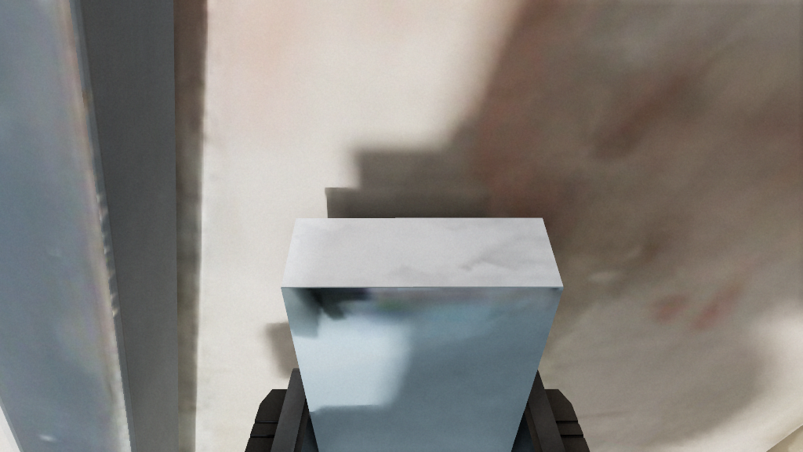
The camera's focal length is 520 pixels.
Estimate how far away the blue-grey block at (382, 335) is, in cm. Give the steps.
Physical size ≈ 5.0 cm
Opposite edges: (291, 335), (548, 335)
Apparent size = 548 - 291 = 257 px
Depth = focal length * physical size / apparent size = 520 * 5.0 / 257 = 10.1 cm
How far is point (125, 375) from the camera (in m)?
0.122
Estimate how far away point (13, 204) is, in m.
0.087
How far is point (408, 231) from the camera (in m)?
0.104
